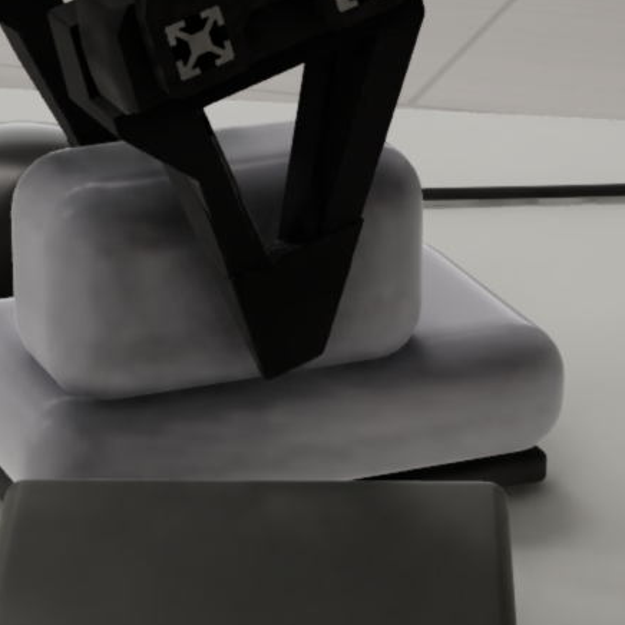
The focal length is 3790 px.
Let me know the depth of the cable @ (519, 192).
Options: 0.920 m | 1.444 m
0.920 m
What's the distance from my viewpoint to pixel (116, 66)?
Options: 0.636 m | 0.309 m
0.636 m
What distance is pixel (568, 234) from the camera at?
Options: 3.045 m | 1.351 m | 0.900 m | 2.028 m
0.900 m
How far off is pixel (344, 622) from the cable @ (519, 192)?
Options: 0.086 m | 0.312 m | 0.164 m
0.312 m
From the camera, how far is pixel (344, 622)?
Options: 0.287 m | 0.622 m | 1.345 m
0.622 m
Is the distance from the camera to pixel (496, 599) smaller than the distance from the camera to pixel (447, 359)?
Options: No | Yes
Yes
Out of pixel (412, 359) and pixel (304, 617), which is closer in?
Options: pixel (412, 359) | pixel (304, 617)
pixel (304, 617)
